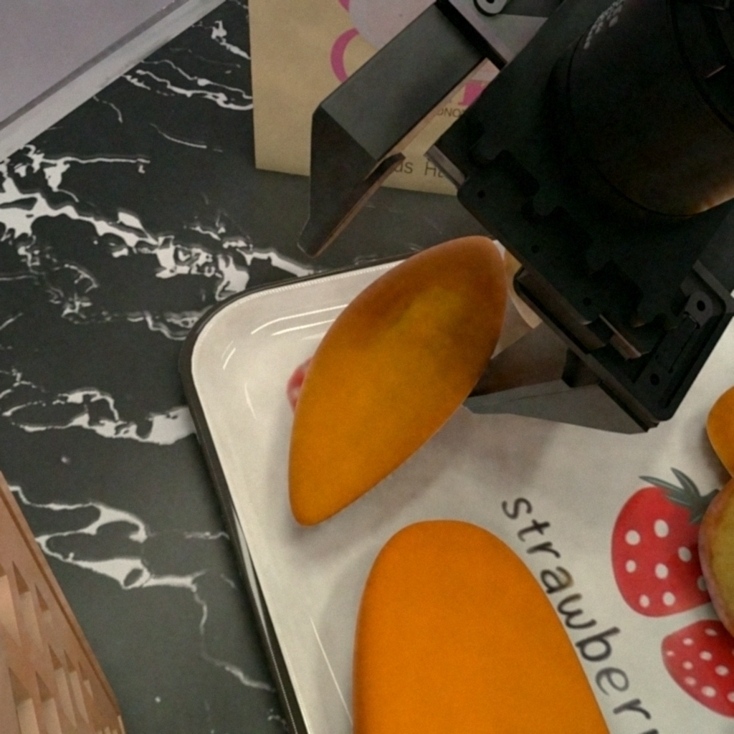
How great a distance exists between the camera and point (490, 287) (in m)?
0.303

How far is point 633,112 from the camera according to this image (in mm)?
185

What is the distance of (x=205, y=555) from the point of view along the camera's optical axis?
29.1 cm

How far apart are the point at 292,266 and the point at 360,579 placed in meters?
0.164

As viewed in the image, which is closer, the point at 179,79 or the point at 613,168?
the point at 613,168

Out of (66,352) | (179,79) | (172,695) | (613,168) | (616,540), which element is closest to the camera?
(613,168)

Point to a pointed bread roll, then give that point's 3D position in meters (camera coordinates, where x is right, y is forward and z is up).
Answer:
[360,439], at (-0.002, 0.263, -0.023)

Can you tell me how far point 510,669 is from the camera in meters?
0.225

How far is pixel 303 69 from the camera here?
39.1 cm

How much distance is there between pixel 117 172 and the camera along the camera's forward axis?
42.5 cm

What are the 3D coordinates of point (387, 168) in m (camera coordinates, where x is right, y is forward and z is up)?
(0.006, 0.226, 0.055)

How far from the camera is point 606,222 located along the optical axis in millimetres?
215

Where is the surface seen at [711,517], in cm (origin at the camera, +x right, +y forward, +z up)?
(12.0, 28.5, -5.3)

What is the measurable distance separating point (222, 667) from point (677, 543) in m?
0.168

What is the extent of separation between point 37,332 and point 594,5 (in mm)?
255

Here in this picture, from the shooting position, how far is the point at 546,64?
0.216 metres

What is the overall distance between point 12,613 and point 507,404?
0.184 metres

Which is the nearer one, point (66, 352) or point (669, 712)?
point (669, 712)
